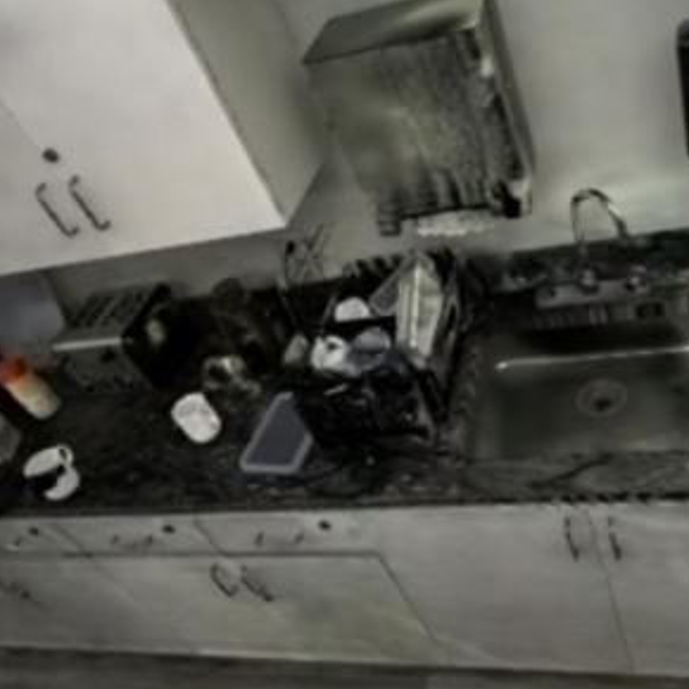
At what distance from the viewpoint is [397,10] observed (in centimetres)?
129.6

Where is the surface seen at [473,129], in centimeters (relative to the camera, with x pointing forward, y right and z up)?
(125.6, 23.6, 38.3)

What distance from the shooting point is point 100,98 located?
4.223ft

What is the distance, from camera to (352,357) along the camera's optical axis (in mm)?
1425

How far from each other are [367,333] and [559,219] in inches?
20.27

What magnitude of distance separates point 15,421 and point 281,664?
3.395 feet

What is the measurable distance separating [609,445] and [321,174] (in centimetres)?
87.3

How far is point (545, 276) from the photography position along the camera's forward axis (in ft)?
5.227

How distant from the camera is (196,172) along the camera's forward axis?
1.340 m

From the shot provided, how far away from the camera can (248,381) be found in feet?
5.906

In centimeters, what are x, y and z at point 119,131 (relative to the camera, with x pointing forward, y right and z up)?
(132.5, -37.6, 37.1)

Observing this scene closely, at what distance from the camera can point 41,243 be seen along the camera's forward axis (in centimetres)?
158.9

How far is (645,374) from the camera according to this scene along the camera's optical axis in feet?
5.046

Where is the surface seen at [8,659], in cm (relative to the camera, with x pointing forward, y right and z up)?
(272.3, -112.7, -108.3)

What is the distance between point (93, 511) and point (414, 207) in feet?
3.266

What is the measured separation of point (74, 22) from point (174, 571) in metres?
1.263

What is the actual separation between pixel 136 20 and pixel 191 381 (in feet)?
3.235

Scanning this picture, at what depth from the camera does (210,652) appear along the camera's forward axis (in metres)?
2.223
